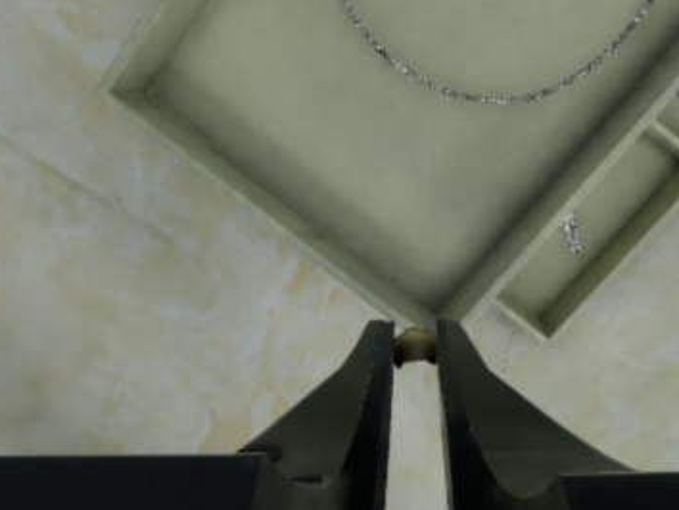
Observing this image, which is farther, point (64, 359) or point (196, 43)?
point (64, 359)

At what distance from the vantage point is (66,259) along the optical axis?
13.97 inches

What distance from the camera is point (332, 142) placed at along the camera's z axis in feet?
0.698

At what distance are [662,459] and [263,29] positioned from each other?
31.3cm

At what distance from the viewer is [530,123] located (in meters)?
0.203

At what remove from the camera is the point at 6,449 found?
38.9 centimetres

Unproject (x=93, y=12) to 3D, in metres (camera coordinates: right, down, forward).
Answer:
(-0.118, -0.119, 0.321)

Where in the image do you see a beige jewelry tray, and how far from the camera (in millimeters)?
(392, 225), 217 millimeters

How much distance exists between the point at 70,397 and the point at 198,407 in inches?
2.90

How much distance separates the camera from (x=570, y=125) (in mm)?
201

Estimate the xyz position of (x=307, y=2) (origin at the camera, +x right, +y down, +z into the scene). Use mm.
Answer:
(-9, -81, 203)

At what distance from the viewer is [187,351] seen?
359 mm

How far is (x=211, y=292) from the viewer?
1.145 ft

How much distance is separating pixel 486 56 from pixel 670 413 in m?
0.246

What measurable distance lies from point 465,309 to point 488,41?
8.7cm

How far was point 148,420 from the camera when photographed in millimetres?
373

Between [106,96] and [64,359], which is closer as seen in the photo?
[106,96]
